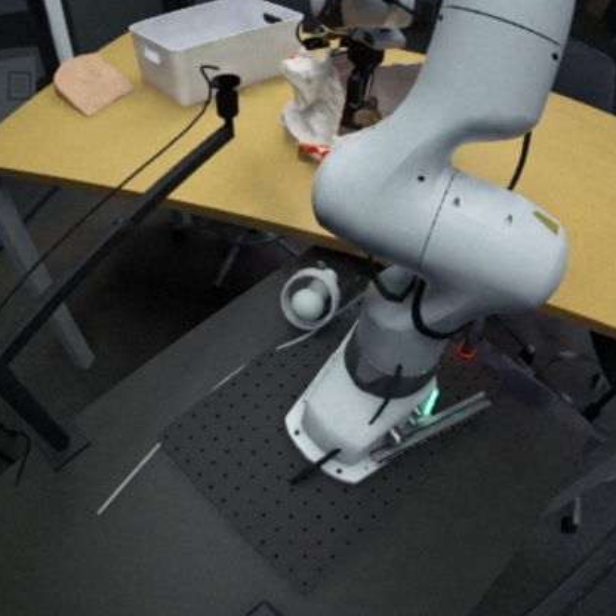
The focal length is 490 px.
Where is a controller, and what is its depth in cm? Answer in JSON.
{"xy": [314, 293], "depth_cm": 75.6}
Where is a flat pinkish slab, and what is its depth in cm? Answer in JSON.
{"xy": [102, 82], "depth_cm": 113.3}
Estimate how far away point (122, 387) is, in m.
0.728
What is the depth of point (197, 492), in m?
0.638
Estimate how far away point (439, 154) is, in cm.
37.0
